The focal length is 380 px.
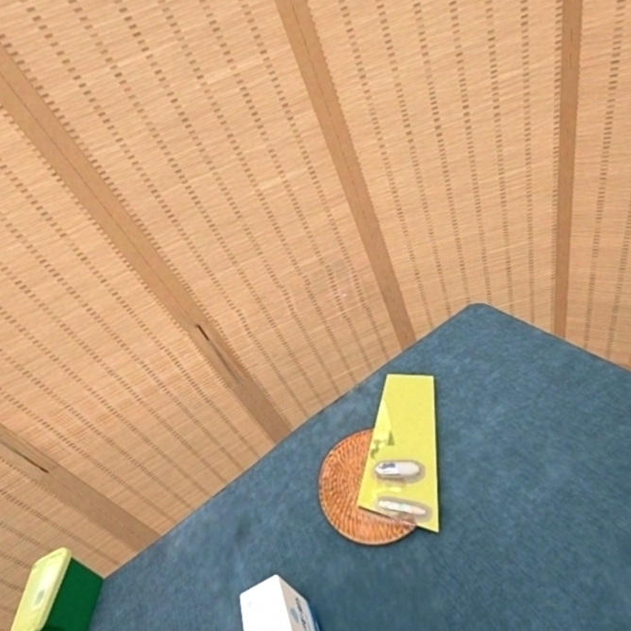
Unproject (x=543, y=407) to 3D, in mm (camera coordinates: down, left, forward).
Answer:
(129, -312, 502)

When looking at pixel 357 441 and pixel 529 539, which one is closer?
pixel 529 539

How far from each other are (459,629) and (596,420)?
0.299 m

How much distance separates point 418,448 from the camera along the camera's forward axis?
0.504 meters

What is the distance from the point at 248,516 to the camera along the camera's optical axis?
520mm

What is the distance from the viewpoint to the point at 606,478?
411 millimetres

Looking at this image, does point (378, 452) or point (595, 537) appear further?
point (378, 452)

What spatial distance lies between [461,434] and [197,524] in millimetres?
393

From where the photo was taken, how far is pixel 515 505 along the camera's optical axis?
16.57 inches

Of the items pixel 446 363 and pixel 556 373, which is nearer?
pixel 556 373

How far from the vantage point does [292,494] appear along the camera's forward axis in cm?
52.4

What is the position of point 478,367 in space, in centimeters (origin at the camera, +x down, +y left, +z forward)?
(8.6, -25.9, 58.8)

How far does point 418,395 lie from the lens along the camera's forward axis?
1.871 feet

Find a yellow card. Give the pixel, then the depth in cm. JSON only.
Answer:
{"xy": [398, 458], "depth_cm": 50.1}

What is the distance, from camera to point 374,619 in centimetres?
38.3

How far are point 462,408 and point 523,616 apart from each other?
0.249m

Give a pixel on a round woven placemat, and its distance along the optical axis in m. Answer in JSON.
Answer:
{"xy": [346, 517], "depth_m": 0.467}

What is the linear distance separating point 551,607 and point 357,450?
26.8cm

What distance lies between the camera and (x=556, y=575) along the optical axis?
0.360 m
